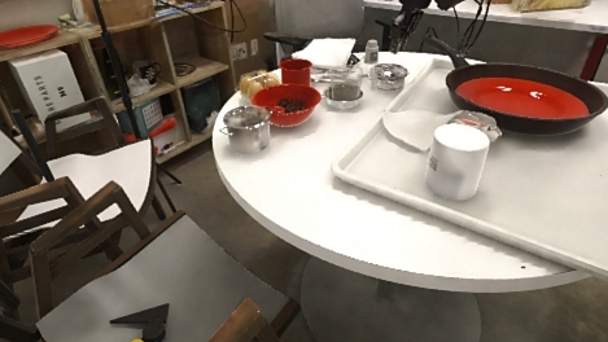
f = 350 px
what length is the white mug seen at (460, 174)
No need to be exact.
5 inches
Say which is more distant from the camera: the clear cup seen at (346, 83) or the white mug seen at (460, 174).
The clear cup
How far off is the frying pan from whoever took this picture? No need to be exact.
30 inches
